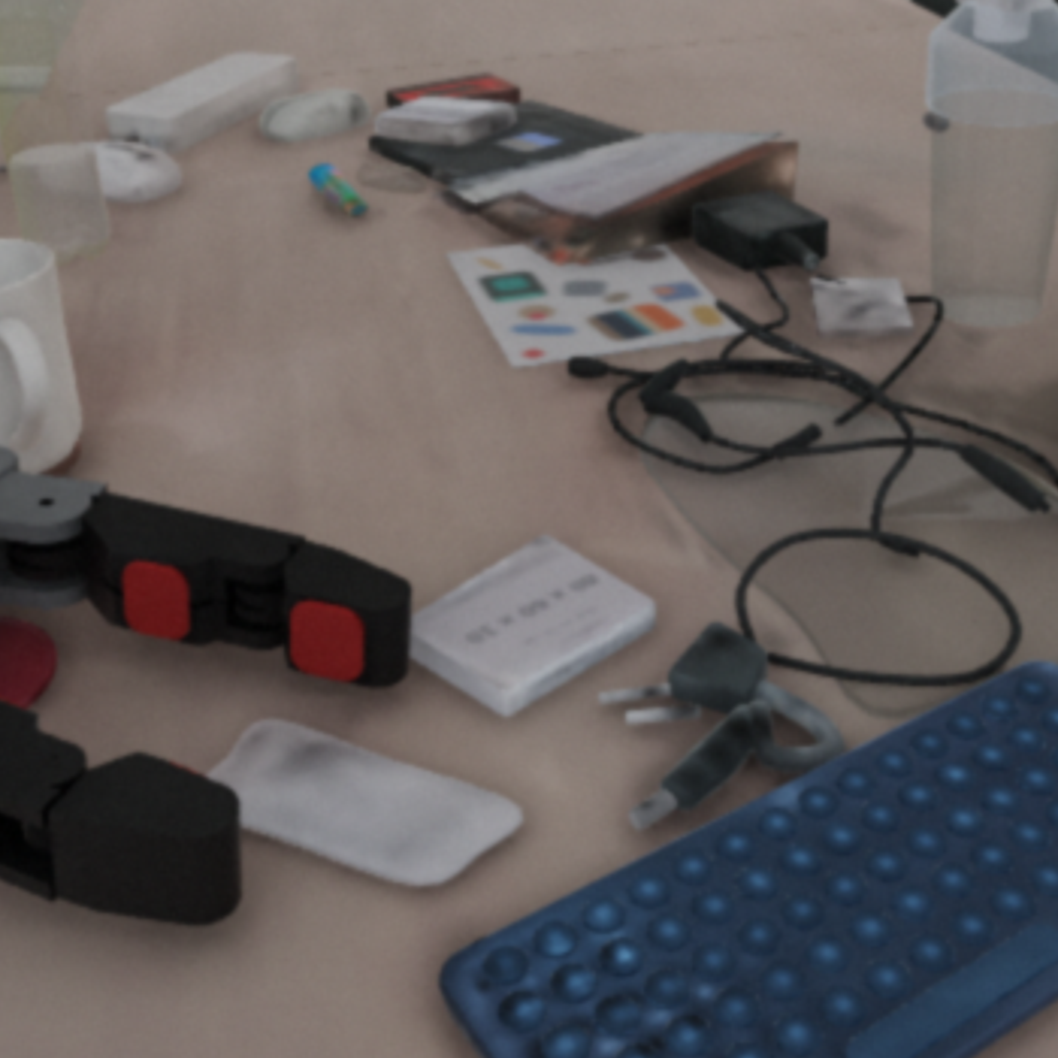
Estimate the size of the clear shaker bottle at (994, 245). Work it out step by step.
Physical size ≈ 12.4 cm
Edge pixels: (993, 326), (997, 127)
Size in the image = sqrt((997 - 993)^2 + (326 - 127)^2) = 199 px
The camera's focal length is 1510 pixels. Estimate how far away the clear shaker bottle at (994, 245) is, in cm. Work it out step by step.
Depth = focal length * physical size / size in the image = 1510 * 12.4 / 199 = 94.1 cm
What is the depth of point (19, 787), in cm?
47.5
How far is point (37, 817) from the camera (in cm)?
47.0
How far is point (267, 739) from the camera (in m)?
0.575
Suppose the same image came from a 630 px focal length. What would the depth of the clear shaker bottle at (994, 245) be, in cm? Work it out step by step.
Depth = focal length * physical size / size in the image = 630 * 12.4 / 199 = 39.3 cm
